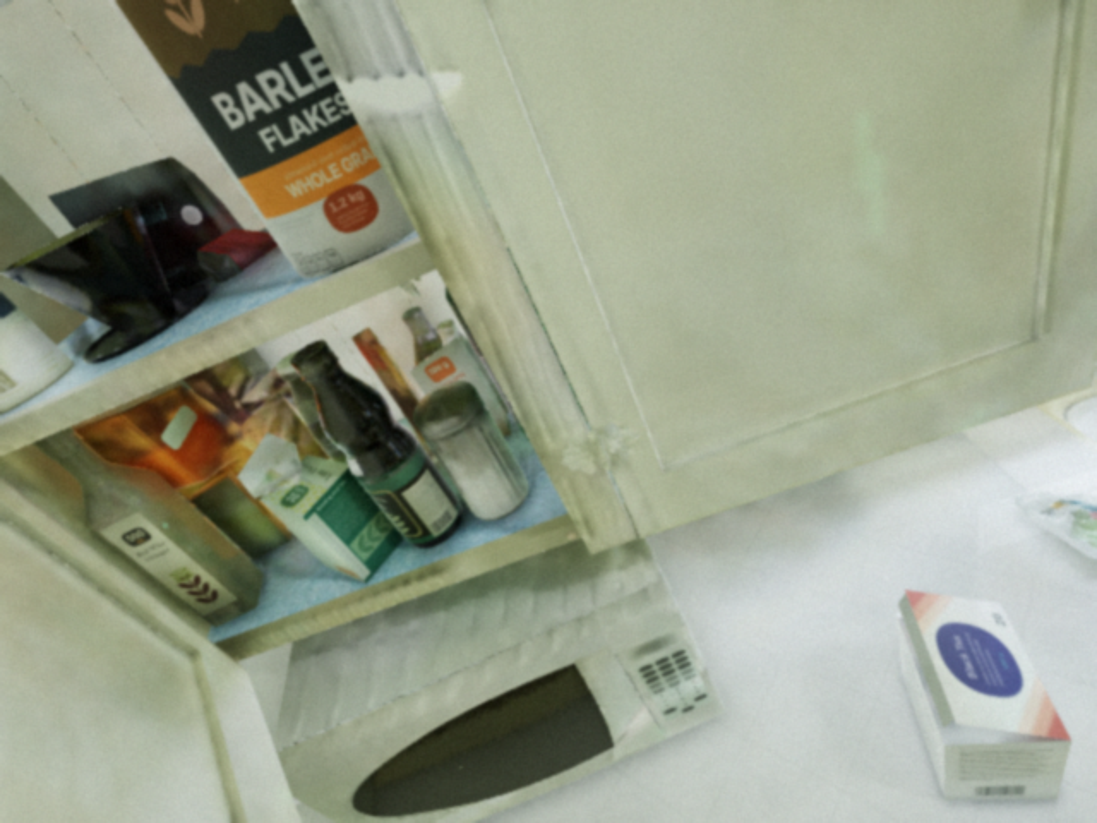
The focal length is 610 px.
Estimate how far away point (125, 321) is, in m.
0.520
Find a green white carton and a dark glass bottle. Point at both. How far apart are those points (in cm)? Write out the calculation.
Green white carton: at (328, 532), depth ≈ 58.5 cm
Dark glass bottle: at (352, 402), depth ≈ 52.9 cm
Gap in the image plane ≈ 13.2 cm
Depth gap = 58.5 - 52.9 = 5.6 cm
Distance = √(gap in the image plane² + depth gap²) = √(13.2² + 5.6²) = 14.3 cm
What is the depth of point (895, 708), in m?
0.684
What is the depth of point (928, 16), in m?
0.342
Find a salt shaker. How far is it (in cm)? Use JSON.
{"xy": [443, 415], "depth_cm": 55.2}
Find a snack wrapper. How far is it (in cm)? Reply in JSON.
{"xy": [1060, 513], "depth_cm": 74.7}
